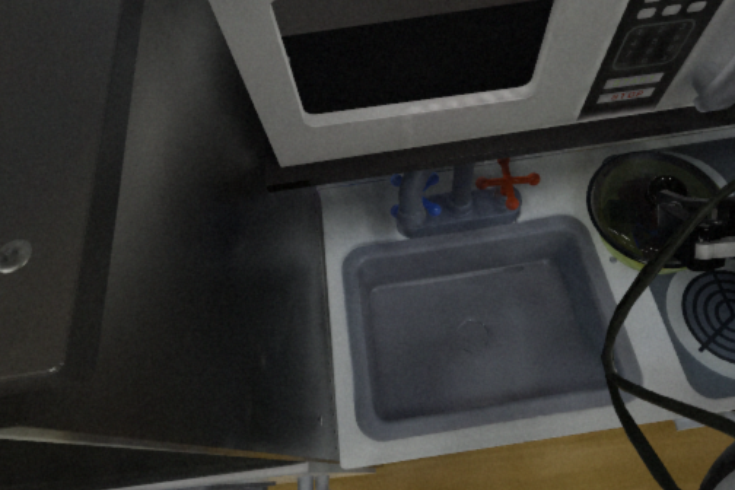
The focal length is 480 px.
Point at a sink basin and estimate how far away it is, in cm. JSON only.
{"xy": [433, 355], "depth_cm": 51.5}
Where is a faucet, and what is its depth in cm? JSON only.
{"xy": [409, 199], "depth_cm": 36.3}
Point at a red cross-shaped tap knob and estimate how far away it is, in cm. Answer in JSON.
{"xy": [512, 203], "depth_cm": 44.4}
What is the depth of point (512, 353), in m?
0.512
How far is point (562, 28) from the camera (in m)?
0.234
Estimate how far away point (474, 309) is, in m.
0.534
